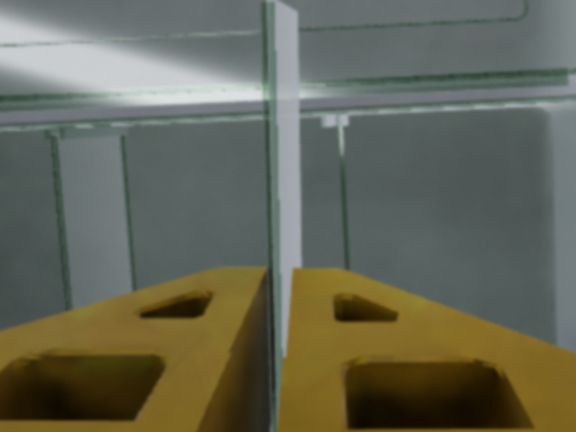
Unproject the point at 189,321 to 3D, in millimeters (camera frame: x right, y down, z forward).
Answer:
(-8, 8, 67)

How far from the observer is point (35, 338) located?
6.4 cm

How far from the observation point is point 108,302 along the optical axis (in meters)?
0.071

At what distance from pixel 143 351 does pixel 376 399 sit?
0.68 inches

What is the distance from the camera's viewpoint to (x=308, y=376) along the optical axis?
5.7 centimetres

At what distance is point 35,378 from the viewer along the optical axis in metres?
0.063

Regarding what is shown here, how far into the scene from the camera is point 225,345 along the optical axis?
0.062m

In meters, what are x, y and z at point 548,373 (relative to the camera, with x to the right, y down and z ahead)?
(0.018, 0.011, 0.056)

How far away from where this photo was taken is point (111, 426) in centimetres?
5.2

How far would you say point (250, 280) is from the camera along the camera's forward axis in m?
0.076

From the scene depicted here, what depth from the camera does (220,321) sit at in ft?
0.219

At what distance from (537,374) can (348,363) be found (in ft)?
0.042

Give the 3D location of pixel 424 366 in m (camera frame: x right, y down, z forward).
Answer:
(0.010, 0.011, 0.060)

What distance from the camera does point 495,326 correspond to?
64 mm
